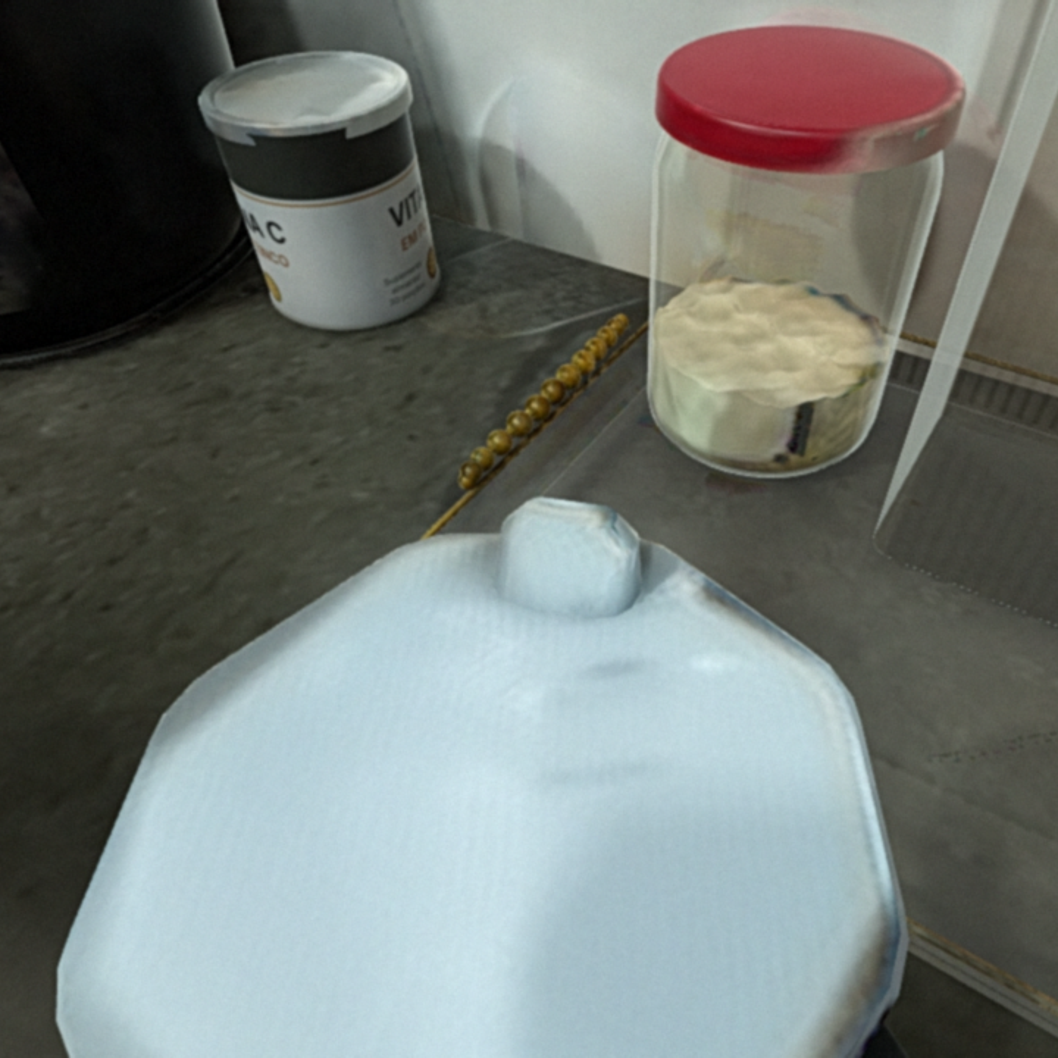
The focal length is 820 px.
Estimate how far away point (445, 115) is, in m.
0.475
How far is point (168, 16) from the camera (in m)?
0.387
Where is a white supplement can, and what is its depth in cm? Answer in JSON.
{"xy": [324, 246], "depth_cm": 39.3}
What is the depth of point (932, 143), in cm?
24.9
